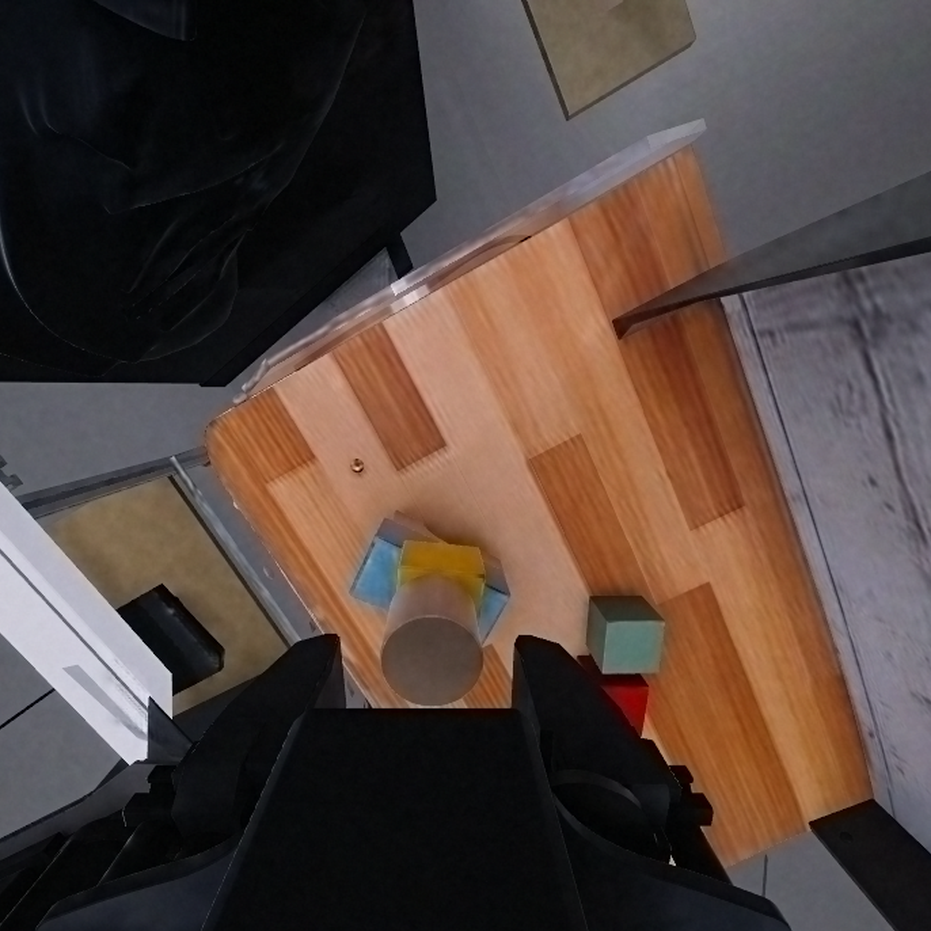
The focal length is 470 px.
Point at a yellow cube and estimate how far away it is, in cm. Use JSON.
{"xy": [413, 554], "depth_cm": 16.6}
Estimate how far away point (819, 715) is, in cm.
27.5
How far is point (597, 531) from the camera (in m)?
0.24
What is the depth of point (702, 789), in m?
0.29
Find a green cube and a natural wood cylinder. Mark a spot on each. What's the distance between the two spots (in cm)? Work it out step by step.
Green cube: at (622, 630), depth ≈ 22.6 cm
Natural wood cylinder: at (445, 631), depth ≈ 12.7 cm
Offset in the image plane ≈ 8.9 cm
Depth offset = 22.6 − 12.7 = 9.9 cm
Distance = √(offset in the image plane² + depth offset²) = √(8.9² + 9.9²) = 13.3 cm
